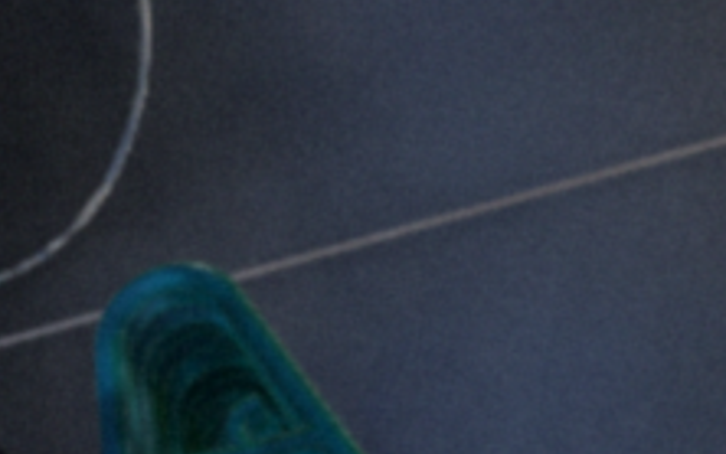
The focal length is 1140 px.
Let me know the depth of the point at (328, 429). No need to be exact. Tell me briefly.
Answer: I'd estimate 28 centimeters.
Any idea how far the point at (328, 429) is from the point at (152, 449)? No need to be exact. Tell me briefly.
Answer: Close to 6 centimeters.
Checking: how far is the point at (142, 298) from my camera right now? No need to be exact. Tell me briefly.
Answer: Depth: 32 centimeters.
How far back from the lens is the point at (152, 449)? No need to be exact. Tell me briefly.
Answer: Depth: 31 centimeters.
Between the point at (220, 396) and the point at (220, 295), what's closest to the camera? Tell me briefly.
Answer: The point at (220, 295) is the nearer one.
